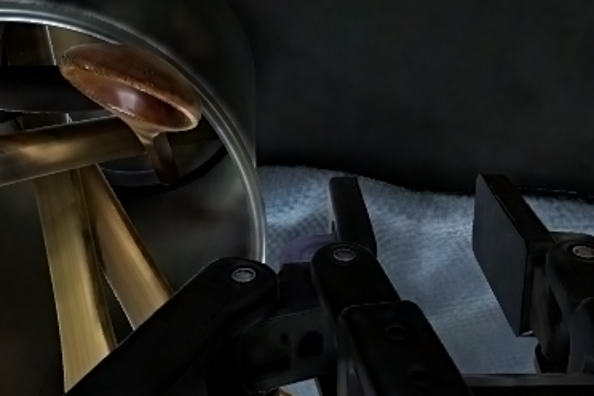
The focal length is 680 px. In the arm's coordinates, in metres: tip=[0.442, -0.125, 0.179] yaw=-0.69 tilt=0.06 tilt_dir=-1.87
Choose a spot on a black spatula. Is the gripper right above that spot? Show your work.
Black spatula: at (16, 80)
Where the gripper would land: (339, 30)
Offset right in the picture ≈ -0.115 m
Offset up in the picture ≈ 0.019 m (measured in the arm's xy plane; from this camera angle, the point appears below the landing spot)
Picture right, in the arm's axes = (cos(yaw), sin(yaw)) = (cos(-0.69), sin(-0.69)) = (0.771, -0.637)
Picture up, in the arm's axes = (-sin(yaw), cos(yaw)) = (0.637, 0.771)
Move = offset right × picture right + offset up × picture up = -0.115 × (0.771, -0.637) + 0.019 × (0.637, 0.771) = (-0.077, 0.088) m
Target = tip + move = (0.442, -0.125) + (-0.077, 0.088) = (0.365, -0.037) m
Distance to move = √((-0.077)² + 0.088²) = 0.117 m
Lined up (within 0.02 m)? 0.117 ≥ 0.02, so no
